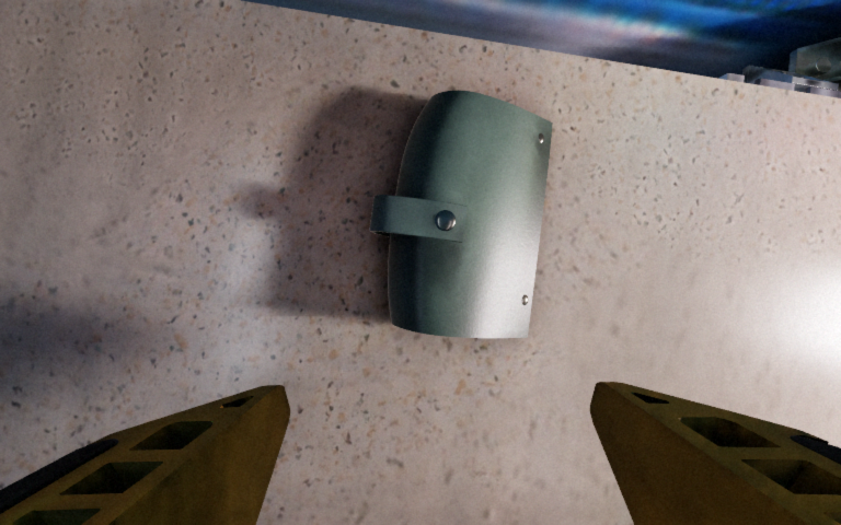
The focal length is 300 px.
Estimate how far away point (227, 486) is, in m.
0.065
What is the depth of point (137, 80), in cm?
13.8
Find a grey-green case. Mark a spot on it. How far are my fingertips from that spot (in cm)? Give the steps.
Where the fingertips would meet: at (436, 397), depth ≈ 9.1 cm
Grey-green case: at (491, 213), depth ≈ 12.4 cm
Forward = object depth − fingertip depth = 12.4 − 9.1 = 3.3 cm
Right of the fingertips ≈ 2.5 cm
Down from the fingertips ≈ -6.2 cm
Straight-line distance = √(forward² + right² + down²) = √(3.3² + 2.5² + (-6.2)²) = 7.5 cm
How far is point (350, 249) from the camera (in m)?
0.139
